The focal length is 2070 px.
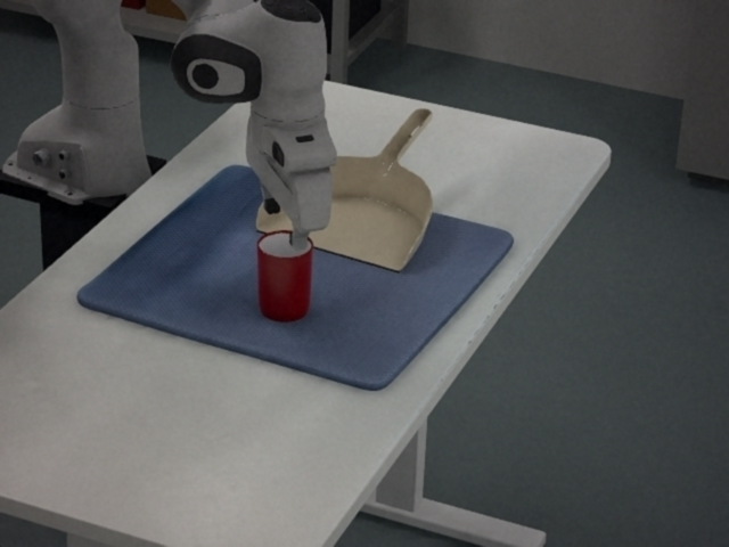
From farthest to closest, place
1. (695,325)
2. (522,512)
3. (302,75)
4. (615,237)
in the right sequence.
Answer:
(615,237) → (695,325) → (522,512) → (302,75)

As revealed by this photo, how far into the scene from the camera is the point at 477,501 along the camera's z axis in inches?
137.15

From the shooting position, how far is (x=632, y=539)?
340.9 cm

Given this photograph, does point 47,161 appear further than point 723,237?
No

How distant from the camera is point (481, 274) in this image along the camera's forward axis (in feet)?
8.79

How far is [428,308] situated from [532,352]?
1319mm

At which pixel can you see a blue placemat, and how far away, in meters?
[175,285], 2.625 meters

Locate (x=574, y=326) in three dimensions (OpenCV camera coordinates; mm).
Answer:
(405, 102, 3980)

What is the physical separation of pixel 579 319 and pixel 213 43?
5.814 ft

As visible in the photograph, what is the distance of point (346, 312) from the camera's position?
8.476 ft

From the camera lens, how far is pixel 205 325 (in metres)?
2.55

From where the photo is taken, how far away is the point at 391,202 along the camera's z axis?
282.2 cm

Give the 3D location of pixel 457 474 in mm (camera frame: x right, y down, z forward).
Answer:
(160, 346, 3549)

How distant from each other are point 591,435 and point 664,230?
791mm

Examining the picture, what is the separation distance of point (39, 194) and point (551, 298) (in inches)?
52.70

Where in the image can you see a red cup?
[288, 291]

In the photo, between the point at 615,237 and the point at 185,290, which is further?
the point at 615,237

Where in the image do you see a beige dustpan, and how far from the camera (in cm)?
(390,219), 278.8 cm

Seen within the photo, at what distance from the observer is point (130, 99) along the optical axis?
9.828 feet

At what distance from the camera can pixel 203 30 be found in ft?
7.81
